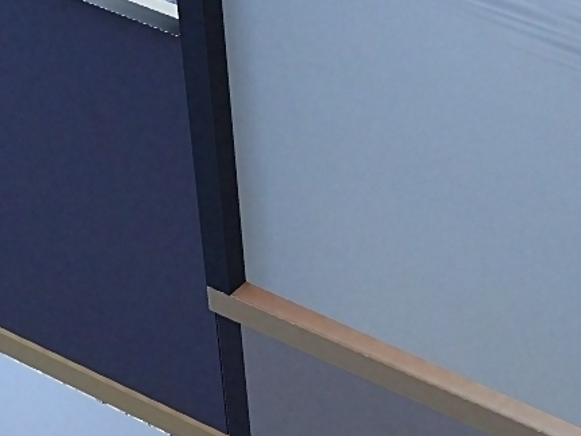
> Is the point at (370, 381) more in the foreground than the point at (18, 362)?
yes
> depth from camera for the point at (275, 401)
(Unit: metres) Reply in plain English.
About 0.914 m from the camera.
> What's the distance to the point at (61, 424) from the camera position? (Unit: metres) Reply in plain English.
The camera is 1.017 m from the point at (61, 424).
